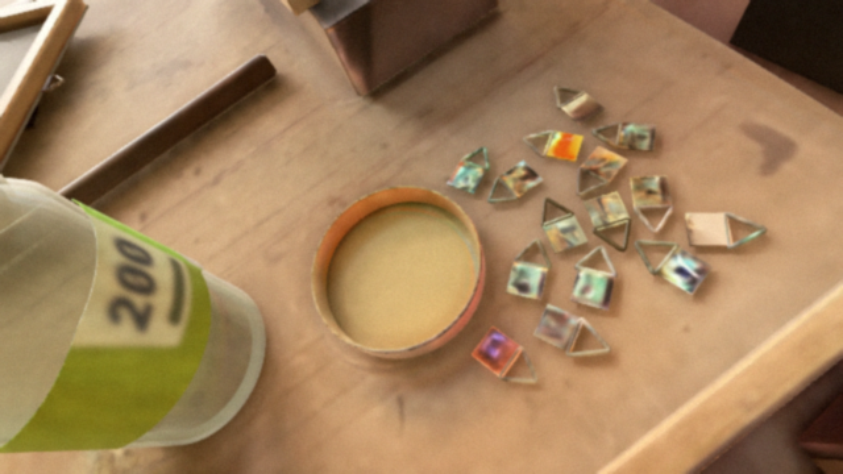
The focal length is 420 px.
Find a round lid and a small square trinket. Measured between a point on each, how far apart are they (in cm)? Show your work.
Round lid: pixel (385, 299), depth ≈ 18.5 cm
Small square trinket: pixel (700, 235), depth ≈ 16.5 cm
Gap in the image plane ≈ 12.9 cm
Depth gap = 18.5 - 16.5 = 2.0 cm
Straight-line distance = √(gap in the image plane² + depth gap²) = √(12.9² + 2.0²) = 13.1 cm
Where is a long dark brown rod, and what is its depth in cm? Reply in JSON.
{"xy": [233, 91], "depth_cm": 25.4}
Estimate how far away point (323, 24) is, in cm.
20.4
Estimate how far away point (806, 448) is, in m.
0.211
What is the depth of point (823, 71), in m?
0.285
